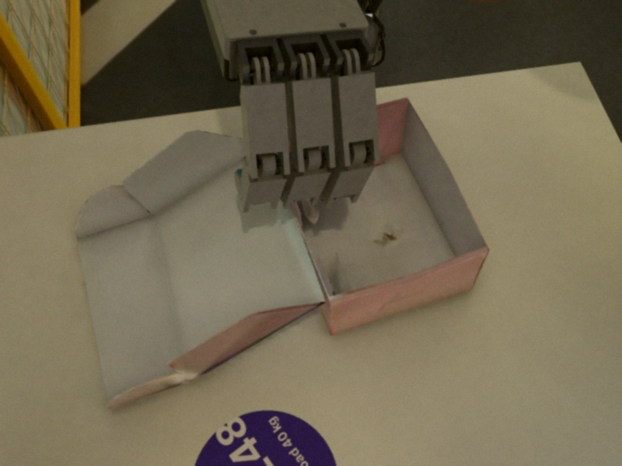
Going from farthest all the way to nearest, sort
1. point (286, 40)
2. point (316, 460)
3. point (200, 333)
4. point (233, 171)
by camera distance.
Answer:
point (233, 171)
point (200, 333)
point (316, 460)
point (286, 40)

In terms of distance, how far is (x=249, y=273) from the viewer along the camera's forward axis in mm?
556

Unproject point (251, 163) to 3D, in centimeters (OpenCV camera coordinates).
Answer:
(-3.9, -4.6, 41.9)

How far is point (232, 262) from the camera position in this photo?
57.0cm

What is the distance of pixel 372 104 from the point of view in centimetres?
43.0

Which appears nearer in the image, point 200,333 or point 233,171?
point 200,333

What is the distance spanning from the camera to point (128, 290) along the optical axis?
0.600 meters

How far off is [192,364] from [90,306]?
145 mm

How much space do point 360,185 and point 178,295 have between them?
0.219 meters

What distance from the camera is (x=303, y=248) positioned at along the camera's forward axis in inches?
21.04

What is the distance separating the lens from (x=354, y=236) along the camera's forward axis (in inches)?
24.55

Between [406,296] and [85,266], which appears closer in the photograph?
[406,296]

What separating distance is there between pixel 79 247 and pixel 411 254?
326mm

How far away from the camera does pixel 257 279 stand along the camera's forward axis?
21.62 inches

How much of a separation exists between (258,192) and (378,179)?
232 millimetres

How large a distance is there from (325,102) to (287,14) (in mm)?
67

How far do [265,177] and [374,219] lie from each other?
0.220 m

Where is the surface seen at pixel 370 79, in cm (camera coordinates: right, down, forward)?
(4.0, -10.3, 42.5)

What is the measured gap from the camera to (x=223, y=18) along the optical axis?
418mm

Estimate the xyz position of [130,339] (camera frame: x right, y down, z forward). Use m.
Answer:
(-0.164, 0.097, 0.575)

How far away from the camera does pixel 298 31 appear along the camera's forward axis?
16.53 inches

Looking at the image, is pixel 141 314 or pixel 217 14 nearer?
pixel 217 14

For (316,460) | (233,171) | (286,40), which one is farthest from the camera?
(233,171)
